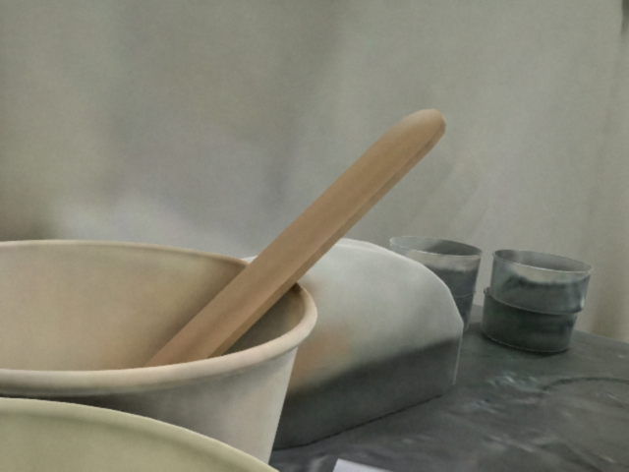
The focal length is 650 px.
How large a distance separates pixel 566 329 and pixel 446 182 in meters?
0.15

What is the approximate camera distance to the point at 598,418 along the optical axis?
21.9cm

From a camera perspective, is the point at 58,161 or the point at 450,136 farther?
the point at 450,136

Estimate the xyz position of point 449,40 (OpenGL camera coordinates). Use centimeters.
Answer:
(7.8, 11.2, -37.5)

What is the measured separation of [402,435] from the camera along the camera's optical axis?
193 mm

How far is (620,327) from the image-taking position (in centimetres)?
119.9

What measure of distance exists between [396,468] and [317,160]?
0.490 ft

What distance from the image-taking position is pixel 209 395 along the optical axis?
79mm

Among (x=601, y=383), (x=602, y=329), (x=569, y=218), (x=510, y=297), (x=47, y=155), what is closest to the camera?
(x=47, y=155)

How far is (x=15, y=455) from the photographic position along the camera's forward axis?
0.201 ft

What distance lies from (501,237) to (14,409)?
0.49 meters

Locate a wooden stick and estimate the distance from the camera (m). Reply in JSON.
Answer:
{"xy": [396, 163], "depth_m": 0.115}

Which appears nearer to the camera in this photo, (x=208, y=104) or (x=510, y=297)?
(x=208, y=104)

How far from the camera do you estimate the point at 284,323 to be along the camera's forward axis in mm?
114

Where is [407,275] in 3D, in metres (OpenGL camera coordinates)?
(0.031, -0.013, -0.221)

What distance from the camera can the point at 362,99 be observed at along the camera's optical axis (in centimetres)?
30.9

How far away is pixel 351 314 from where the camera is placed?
19.2 centimetres

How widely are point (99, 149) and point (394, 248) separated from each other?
0.14m

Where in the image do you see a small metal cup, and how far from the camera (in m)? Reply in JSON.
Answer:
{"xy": [535, 284], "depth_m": 0.267}
